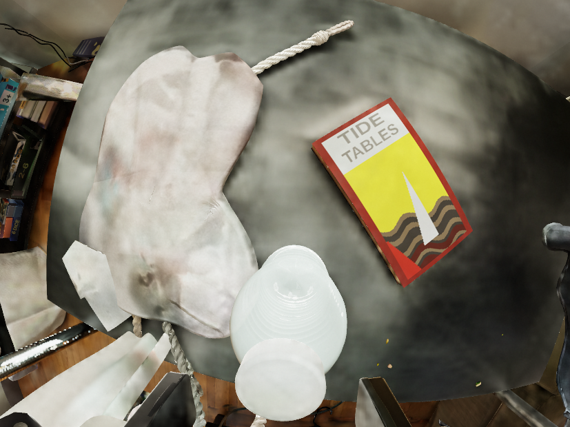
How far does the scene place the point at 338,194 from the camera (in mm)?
268

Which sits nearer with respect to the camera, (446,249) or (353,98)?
(446,249)

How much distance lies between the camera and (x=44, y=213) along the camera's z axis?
30.64 inches

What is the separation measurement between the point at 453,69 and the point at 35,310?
4.377 ft

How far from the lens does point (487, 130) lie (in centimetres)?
26.0

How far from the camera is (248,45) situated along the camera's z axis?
0.280 metres

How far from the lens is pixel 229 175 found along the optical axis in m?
0.275

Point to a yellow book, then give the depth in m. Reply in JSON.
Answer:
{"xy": [413, 213], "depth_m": 0.244}

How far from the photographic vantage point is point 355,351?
0.260 m

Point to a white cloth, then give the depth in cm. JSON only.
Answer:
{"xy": [156, 147], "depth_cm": 23.4}

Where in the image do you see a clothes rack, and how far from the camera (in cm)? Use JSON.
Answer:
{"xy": [44, 346], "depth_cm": 19.2}

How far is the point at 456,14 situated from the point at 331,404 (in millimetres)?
1295

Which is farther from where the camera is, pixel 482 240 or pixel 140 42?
pixel 140 42

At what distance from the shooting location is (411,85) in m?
0.268

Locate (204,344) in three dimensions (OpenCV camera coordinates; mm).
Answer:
(-97, 156, 270)

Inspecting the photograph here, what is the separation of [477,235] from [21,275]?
4.252 feet

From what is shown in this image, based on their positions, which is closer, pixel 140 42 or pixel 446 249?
pixel 446 249

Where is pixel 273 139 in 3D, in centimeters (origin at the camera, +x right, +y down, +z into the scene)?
(-1.2, -8.1, 27.3)

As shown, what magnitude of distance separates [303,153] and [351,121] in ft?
0.203

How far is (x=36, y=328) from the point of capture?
567mm
